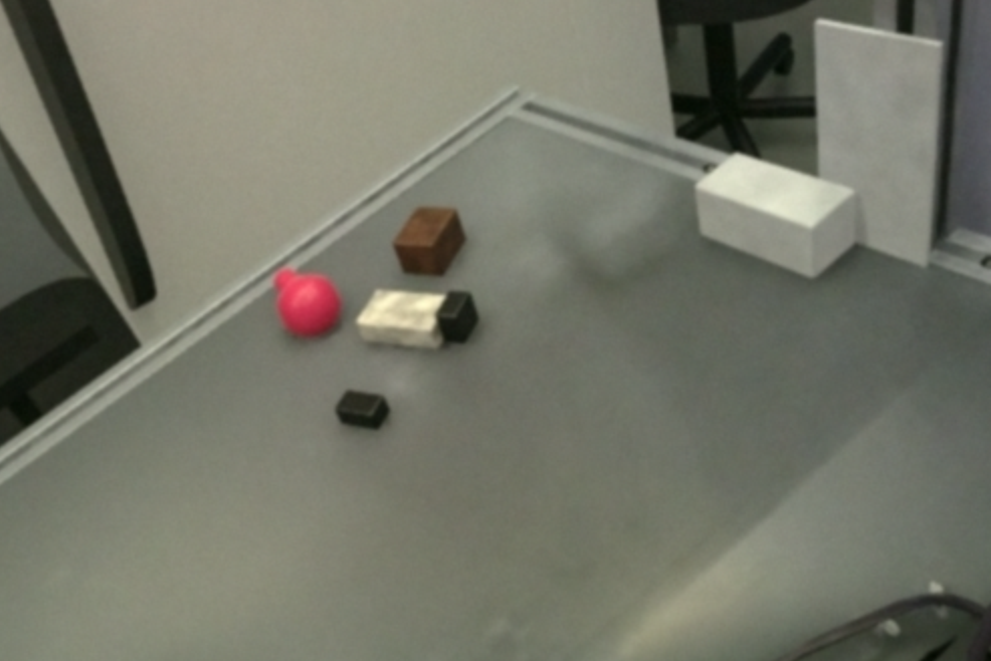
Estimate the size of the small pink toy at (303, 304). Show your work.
Physical size ≈ 5.2 cm
Edges: (277, 299), (339, 311)
Size in the image = sqrt((339 - 277)^2 + (311 - 299)^2) = 63 px
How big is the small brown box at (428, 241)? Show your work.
Physical size ≈ 6.3 cm
Edges: (408, 272), (451, 209)
Size in the image = sqrt((451 - 408)^2 + (272 - 209)^2) = 76 px
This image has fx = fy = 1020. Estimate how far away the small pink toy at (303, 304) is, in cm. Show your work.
Depth = focal length * physical size / size in the image = 1020 * 5.2 / 63 = 84.2 cm
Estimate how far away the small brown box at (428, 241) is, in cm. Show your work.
Depth = focal length * physical size / size in the image = 1020 * 6.3 / 76 = 84.6 cm
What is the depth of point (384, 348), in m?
0.81
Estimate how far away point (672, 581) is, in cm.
58.2
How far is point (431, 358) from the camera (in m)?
0.78
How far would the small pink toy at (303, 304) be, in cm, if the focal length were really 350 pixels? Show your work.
Depth = focal length * physical size / size in the image = 350 * 5.2 / 63 = 28.9 cm
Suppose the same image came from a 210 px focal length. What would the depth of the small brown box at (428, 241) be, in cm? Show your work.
Depth = focal length * physical size / size in the image = 210 * 6.3 / 76 = 17.4 cm
